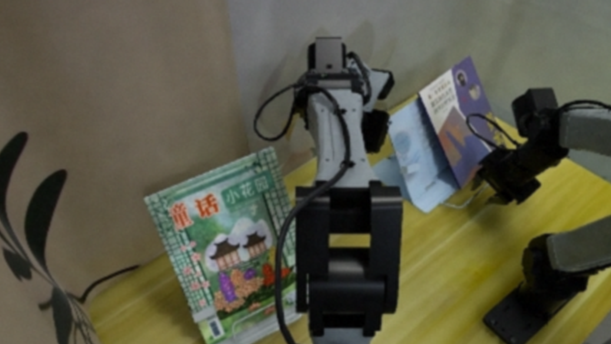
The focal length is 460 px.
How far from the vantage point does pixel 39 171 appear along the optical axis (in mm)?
578

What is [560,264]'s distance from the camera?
676 mm

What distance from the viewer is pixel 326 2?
0.782 meters

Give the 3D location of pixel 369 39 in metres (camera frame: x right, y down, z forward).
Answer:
(0.124, -0.261, 0.920)

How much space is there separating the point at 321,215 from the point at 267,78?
44.7 cm

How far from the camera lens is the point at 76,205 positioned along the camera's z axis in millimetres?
654

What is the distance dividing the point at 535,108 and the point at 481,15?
37.1cm

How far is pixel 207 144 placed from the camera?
0.752m

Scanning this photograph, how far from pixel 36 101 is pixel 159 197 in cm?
20.7

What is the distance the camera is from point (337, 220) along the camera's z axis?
412 millimetres

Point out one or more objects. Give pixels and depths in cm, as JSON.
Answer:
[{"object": "white reading stand", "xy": [238, 338], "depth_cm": 75.0}]

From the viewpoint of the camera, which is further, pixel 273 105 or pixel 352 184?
pixel 273 105

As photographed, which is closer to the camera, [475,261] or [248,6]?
[248,6]

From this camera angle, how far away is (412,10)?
95.5cm

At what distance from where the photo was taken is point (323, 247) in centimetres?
39.1

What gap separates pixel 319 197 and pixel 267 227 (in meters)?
0.364

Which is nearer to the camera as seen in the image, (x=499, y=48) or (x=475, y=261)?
(x=475, y=261)

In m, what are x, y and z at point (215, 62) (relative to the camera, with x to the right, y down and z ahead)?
(-0.131, -0.159, 0.660)
